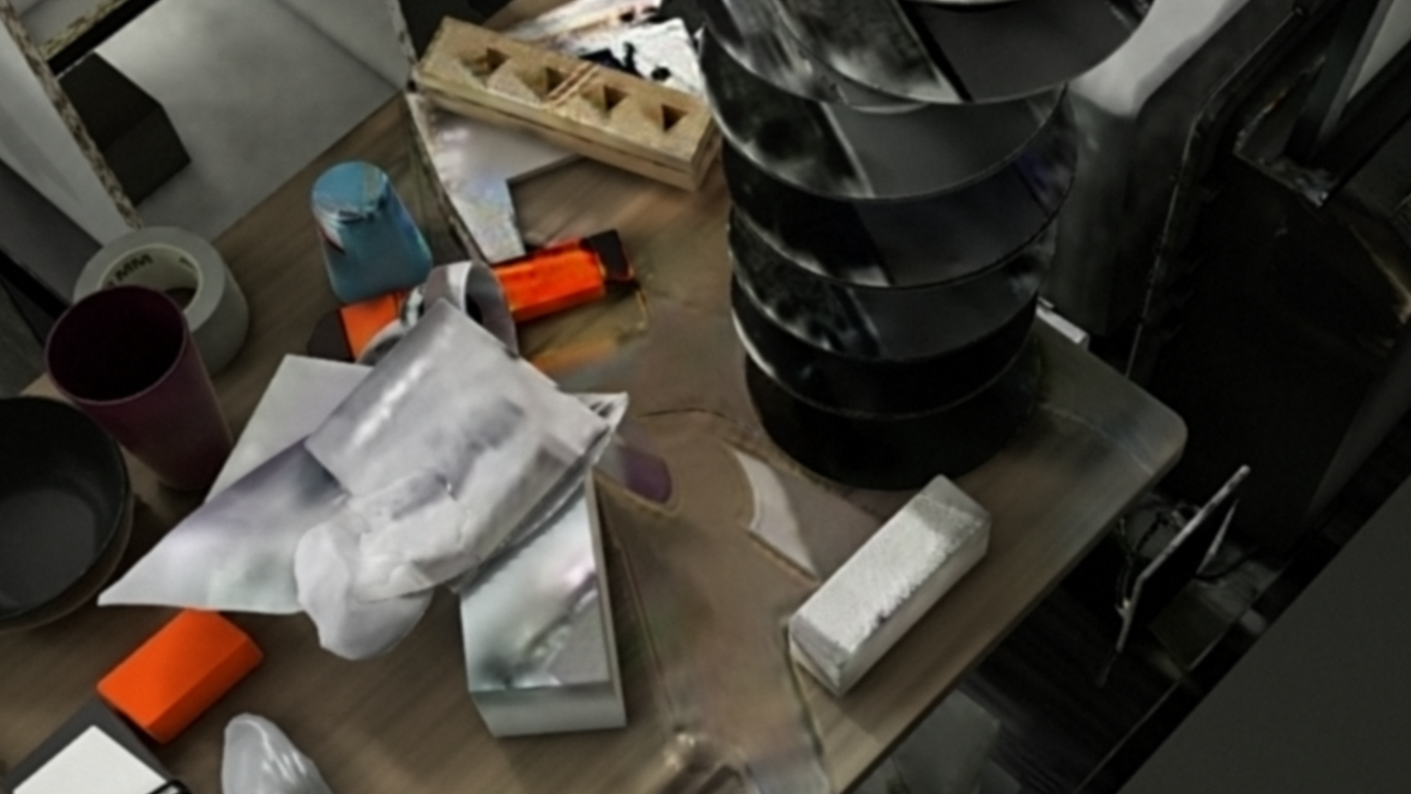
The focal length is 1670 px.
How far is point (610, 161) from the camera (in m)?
1.236
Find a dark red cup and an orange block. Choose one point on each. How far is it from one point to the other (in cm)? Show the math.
Dark red cup: pixel (129, 357), depth ≈ 110.8 cm
Orange block: pixel (181, 650), depth ≈ 106.7 cm
Difference in the image plane ≈ 20.0 cm
Depth difference = 110.8 - 106.7 = 4.1 cm
Distance = √(difference in the image plane² + depth difference²) = √(20.0² + 4.1²) = 20.4 cm
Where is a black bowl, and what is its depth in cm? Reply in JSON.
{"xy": [42, 537], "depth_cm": 114.0}
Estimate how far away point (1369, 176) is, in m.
1.383
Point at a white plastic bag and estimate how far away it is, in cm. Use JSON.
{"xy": [376, 486], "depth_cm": 103.6}
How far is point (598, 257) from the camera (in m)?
1.193
